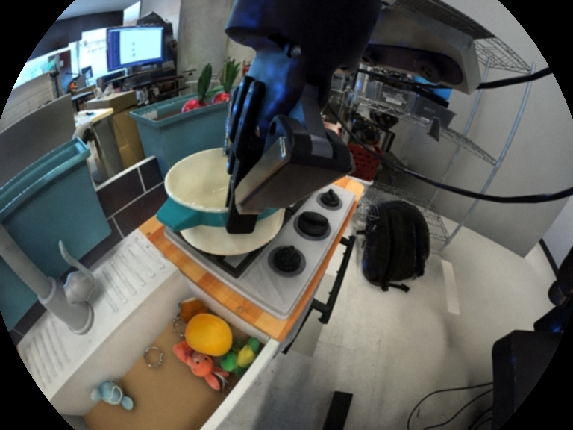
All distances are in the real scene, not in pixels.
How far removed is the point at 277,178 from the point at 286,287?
0.626ft

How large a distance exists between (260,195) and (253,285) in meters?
0.170

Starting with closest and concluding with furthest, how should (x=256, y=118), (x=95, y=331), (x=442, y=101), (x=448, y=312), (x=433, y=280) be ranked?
(x=256, y=118), (x=95, y=331), (x=442, y=101), (x=448, y=312), (x=433, y=280)

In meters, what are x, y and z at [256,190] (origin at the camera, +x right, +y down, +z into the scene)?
(-0.013, -0.010, 0.088)

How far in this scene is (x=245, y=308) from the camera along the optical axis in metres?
0.225

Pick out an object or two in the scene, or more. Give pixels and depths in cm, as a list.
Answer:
- stove knob (283, 261): 24.8 cm
- yellow-orange fruit (208, 340): 20.9 cm
- backpack (395, 260): 87.7 cm
- tap (74, 263): 13.4 cm

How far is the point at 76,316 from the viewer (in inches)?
5.17

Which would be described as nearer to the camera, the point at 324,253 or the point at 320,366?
the point at 324,253

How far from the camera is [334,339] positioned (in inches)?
27.98

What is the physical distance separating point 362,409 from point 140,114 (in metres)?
1.033

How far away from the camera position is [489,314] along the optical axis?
0.768 meters

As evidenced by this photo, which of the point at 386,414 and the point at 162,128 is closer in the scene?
the point at 162,128

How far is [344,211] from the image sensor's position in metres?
0.361

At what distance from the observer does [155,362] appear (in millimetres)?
217

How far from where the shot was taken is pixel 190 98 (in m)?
0.311

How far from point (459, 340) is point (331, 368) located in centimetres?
74.6

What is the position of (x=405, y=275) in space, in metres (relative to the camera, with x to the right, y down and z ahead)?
(0.593, 0.299, 0.891)

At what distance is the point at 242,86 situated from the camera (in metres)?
0.103
